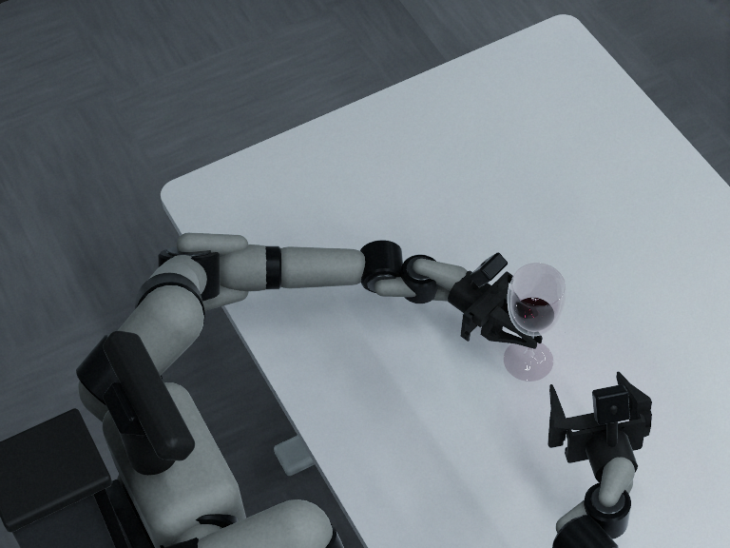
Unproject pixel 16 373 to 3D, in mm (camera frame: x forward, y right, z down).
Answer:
(3258, -752, 214)

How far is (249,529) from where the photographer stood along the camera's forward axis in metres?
1.730

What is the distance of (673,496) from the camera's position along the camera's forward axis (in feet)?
7.015

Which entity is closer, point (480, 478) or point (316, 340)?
point (480, 478)

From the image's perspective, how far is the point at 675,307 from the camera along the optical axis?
7.643 ft

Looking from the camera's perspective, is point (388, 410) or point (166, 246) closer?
point (388, 410)

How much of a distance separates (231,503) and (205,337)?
1.520m

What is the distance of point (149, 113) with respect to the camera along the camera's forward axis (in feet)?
12.113

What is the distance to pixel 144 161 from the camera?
3601mm

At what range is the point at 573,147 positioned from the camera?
8.309 ft

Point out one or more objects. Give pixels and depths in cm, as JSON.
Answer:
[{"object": "wine glass", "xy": [535, 295], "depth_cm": 213.3}]

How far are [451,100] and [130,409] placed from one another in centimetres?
110.3

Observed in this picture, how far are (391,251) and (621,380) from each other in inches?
15.92

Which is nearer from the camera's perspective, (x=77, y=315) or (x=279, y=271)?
(x=279, y=271)

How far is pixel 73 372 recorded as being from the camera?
325.2cm

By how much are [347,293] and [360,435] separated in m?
0.259

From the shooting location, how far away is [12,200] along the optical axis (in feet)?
11.647

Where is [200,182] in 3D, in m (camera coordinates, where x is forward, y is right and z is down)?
(2.531, -0.276, -0.154)
